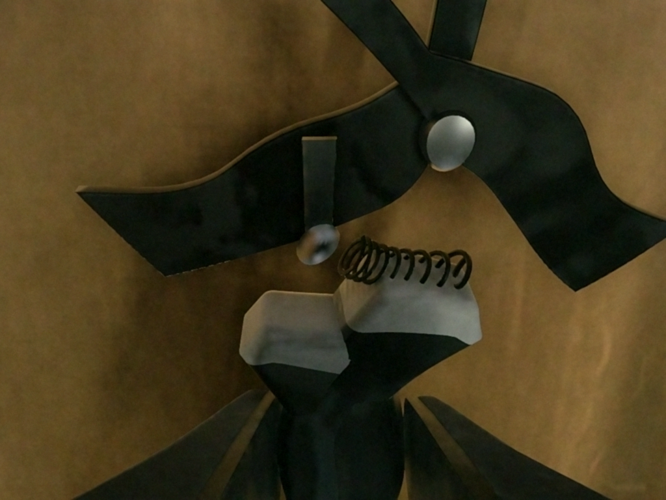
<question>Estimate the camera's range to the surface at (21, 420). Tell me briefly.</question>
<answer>15.4 centimeters, roughly.</answer>
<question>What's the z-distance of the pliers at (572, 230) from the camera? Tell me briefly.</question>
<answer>10.0 centimeters or so.</answer>
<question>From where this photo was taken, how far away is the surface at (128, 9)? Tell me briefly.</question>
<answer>Looks like 12.4 centimeters.</answer>
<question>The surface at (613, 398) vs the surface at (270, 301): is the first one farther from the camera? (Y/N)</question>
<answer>Y</answer>
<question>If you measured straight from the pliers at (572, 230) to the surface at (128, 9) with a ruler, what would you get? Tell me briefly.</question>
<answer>~7.8 centimeters</answer>
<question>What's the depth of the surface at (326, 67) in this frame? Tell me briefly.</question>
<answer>I'd say 12.7 centimeters.</answer>
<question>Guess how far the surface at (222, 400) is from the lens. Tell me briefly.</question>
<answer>Around 15.1 centimeters.</answer>
